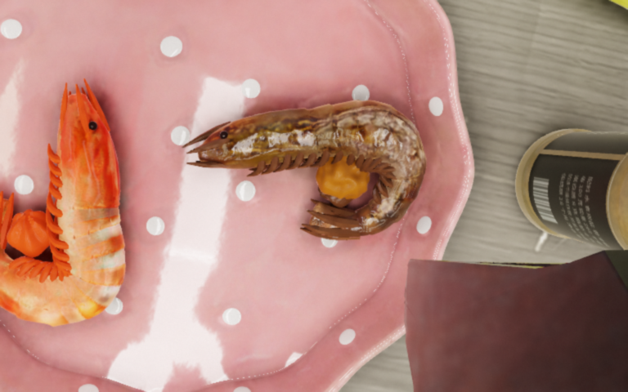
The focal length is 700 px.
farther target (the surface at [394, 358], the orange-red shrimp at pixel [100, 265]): The surface at [394, 358].
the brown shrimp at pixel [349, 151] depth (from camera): 22.9 centimetres.
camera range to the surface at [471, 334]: 6.9 centimetres.
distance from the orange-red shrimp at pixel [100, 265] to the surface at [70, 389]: 4.6 centimetres.
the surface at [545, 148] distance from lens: 24.5 centimetres.
